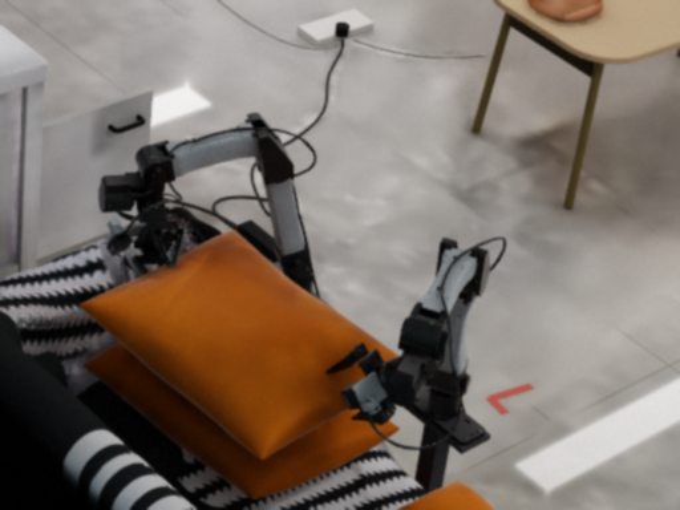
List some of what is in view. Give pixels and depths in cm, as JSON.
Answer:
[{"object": "table", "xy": [654, 36], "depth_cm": 573.8}]

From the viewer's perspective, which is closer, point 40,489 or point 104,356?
point 40,489

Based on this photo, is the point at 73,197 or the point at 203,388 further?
the point at 73,197

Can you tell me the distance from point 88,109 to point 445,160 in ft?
4.540

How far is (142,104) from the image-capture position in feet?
16.621

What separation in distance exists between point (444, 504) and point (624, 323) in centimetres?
149.0

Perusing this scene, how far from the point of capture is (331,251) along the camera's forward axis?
5.648 metres

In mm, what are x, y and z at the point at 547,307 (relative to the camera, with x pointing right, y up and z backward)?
(520, -131, -5559)

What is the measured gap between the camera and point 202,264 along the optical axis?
4392 millimetres

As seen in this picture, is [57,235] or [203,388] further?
[57,235]

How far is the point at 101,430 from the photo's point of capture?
396.9 centimetres

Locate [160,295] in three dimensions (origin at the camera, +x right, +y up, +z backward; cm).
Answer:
(-34.9, -7.8, -430.2)

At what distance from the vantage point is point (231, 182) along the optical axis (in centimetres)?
585.0

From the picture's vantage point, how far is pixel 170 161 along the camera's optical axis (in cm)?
441.7

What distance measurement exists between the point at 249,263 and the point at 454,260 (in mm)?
473

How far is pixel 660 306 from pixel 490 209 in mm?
552

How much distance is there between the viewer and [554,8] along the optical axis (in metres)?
5.736

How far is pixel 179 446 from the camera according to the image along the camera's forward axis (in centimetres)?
433.3
